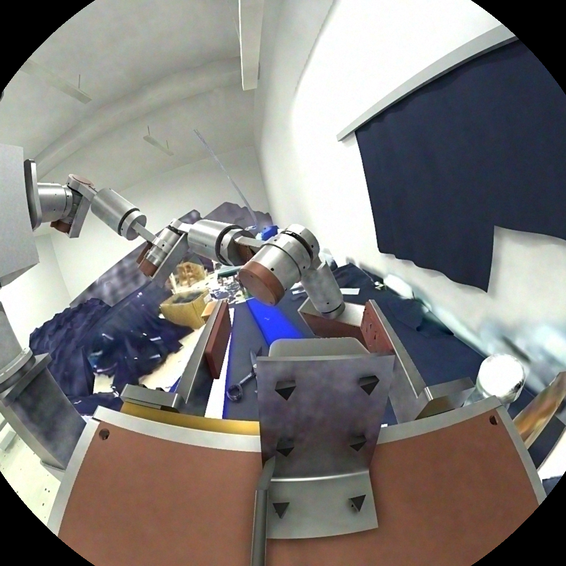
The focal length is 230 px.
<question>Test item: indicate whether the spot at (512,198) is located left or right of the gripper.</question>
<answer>Right, judging by the image.</answer>
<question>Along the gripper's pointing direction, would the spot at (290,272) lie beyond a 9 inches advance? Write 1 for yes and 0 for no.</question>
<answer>0</answer>
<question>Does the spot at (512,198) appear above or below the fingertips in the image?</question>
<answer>The spot at (512,198) appears above the fingertips in the image.</answer>
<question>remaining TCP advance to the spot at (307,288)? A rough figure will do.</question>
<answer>The spot at (307,288): 0.19 meters.</answer>
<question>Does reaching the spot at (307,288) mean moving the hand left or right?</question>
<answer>Right!</answer>
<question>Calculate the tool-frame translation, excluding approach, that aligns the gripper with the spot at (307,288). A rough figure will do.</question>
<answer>The gripper should go 0.03 meters right and 0.09 meters down.</answer>
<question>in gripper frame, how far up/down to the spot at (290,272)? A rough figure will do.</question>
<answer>In the end effector's frame, the vertical correction needed to align with the spot at (290,272) is 0.04 meters down.</answer>
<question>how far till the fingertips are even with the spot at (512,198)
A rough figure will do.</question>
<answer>Around 0.17 meters to go.</answer>
